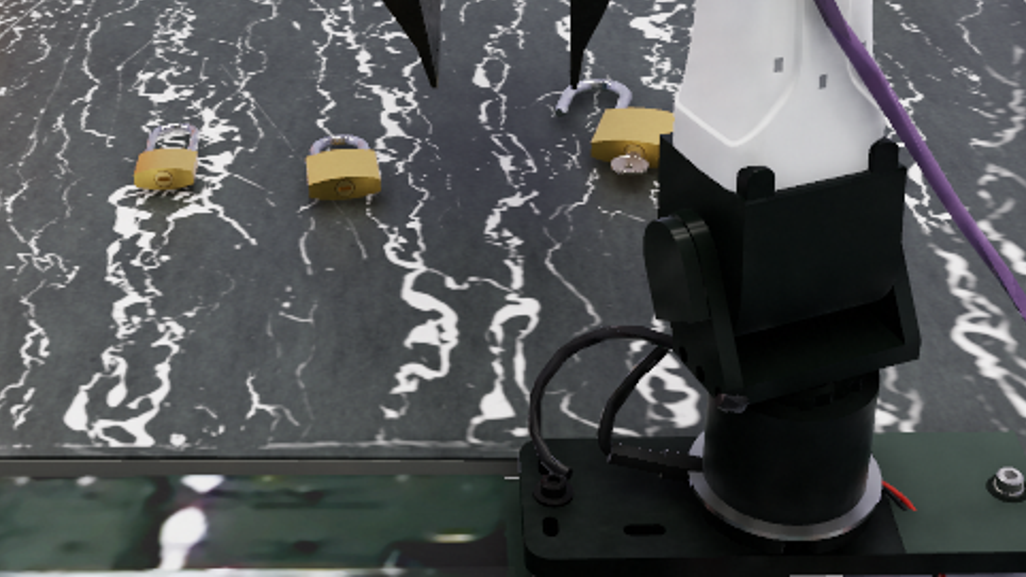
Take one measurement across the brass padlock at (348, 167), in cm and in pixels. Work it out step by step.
Physical span ≈ 3.7 cm
Endpoints: (307, 167), (378, 167)
Apparent span = 378 − 307 = 71 px
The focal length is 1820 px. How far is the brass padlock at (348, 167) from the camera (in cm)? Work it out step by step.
Depth = focal length × physical span ÷ apparent span = 1820 × 3.7 ÷ 71 = 94.8 cm
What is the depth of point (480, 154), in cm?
97.7
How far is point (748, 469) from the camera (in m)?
0.66
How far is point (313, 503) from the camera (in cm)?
72.3
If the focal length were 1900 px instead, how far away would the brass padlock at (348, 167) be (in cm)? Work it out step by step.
Depth = focal length × physical span ÷ apparent span = 1900 × 3.7 ÷ 71 = 99.0 cm
